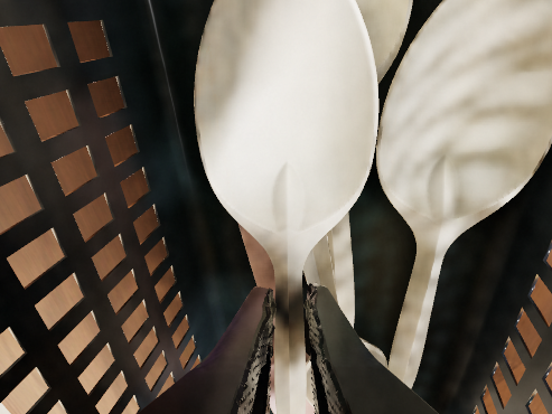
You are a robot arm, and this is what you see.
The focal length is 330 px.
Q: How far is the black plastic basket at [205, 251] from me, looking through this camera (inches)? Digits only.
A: 5
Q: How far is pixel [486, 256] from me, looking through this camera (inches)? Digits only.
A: 4
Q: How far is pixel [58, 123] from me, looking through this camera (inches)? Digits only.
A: 5
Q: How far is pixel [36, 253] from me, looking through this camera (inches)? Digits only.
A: 6
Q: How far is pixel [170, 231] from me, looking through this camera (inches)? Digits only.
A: 4
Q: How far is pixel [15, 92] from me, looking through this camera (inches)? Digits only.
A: 2
